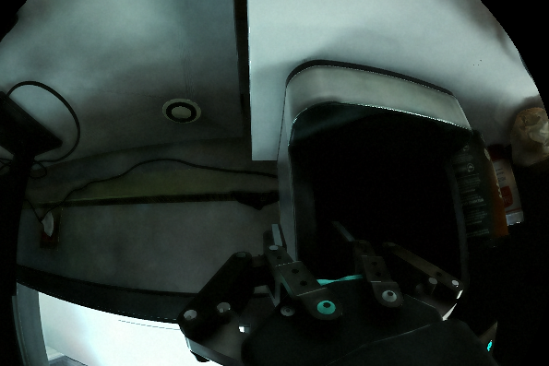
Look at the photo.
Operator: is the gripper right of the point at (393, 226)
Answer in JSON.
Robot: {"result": false}
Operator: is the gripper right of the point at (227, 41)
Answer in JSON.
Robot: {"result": true}
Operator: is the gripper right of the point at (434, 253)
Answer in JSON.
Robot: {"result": false}
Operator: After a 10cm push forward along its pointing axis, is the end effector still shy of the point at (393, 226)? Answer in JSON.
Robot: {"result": false}
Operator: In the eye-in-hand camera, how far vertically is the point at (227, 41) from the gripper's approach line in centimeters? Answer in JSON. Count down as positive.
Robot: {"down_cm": -21.4}
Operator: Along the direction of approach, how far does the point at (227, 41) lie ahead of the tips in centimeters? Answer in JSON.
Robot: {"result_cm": 13.6}
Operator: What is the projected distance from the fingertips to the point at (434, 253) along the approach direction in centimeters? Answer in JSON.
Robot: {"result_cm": 1.4}
